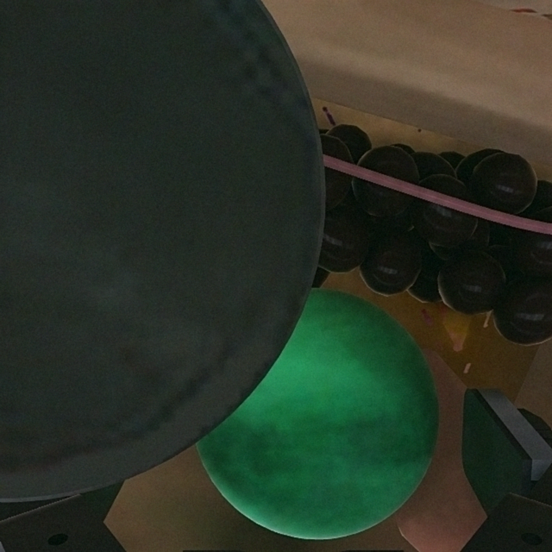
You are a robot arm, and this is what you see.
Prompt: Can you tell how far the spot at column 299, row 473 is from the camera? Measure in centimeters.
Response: Close to 13.2 centimeters.

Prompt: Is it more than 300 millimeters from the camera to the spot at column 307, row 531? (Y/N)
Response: N

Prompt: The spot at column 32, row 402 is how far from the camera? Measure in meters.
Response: 0.063 meters, roughly.

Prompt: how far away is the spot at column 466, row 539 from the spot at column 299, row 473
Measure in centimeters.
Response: Estimated: 4.6 centimeters.

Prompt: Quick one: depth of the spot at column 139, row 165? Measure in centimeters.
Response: 6.3 centimeters or so.

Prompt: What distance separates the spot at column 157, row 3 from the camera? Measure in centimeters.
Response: Maybe 6.2 centimeters.

